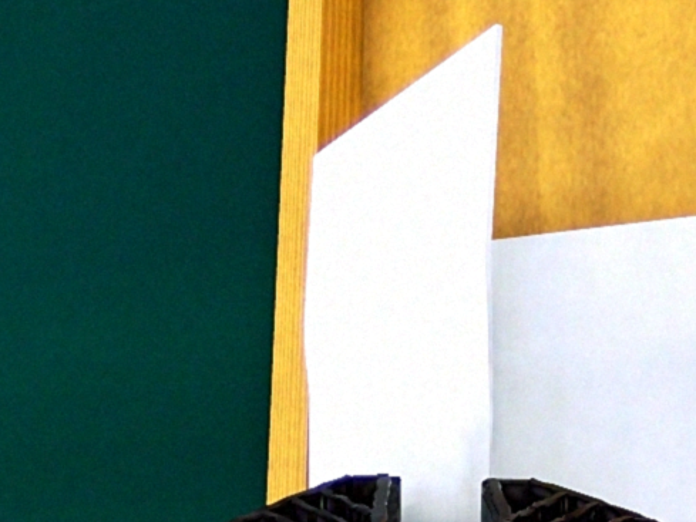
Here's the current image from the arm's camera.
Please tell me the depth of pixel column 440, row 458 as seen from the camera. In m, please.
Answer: Estimated at 0.150 m.
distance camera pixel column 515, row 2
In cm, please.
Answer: Roughly 24.9 cm.
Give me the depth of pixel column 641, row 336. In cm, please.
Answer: 21.1 cm, roughly.
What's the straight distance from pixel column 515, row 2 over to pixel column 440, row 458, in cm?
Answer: It comes to 12.6 cm.
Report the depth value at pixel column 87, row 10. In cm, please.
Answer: Roughly 32.8 cm from the viewpoint.
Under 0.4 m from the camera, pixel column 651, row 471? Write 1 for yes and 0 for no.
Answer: 1
